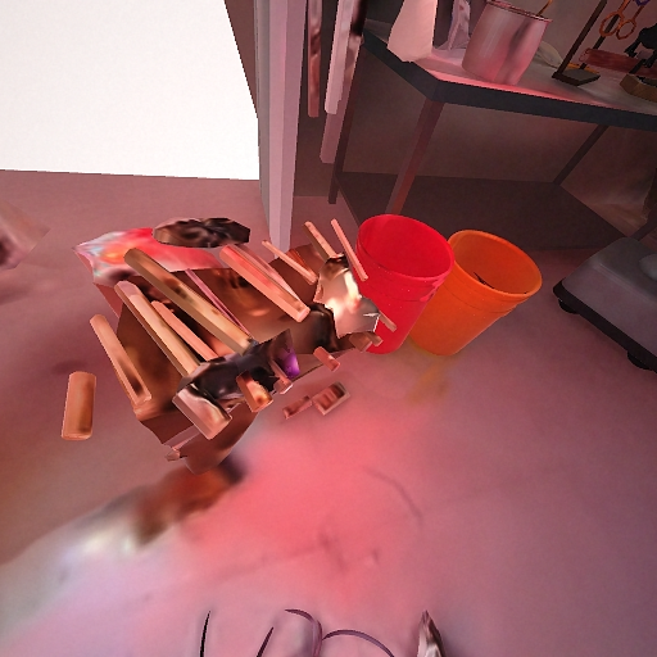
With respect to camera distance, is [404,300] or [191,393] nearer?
[191,393]

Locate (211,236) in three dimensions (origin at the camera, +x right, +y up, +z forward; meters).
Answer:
(-0.271, 0.212, 0.642)

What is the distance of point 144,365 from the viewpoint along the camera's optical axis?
23.43 inches

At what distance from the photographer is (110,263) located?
736 mm

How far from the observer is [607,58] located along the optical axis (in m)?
0.773

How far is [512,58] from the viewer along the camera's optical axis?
680mm

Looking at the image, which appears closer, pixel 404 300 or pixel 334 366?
pixel 334 366

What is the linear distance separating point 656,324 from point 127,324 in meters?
1.840

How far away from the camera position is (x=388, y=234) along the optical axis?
0.950 meters

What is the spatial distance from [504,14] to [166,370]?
3.653 feet

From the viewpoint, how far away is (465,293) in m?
0.852

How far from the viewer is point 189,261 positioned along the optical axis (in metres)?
0.887

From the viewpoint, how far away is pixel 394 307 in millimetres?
842

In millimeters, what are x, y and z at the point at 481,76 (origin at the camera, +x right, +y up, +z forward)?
(397, 653, 721)

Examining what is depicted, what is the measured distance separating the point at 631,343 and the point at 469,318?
2.996 feet

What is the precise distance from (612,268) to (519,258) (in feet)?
2.023

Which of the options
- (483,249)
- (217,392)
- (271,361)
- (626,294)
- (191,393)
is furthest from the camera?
(626,294)
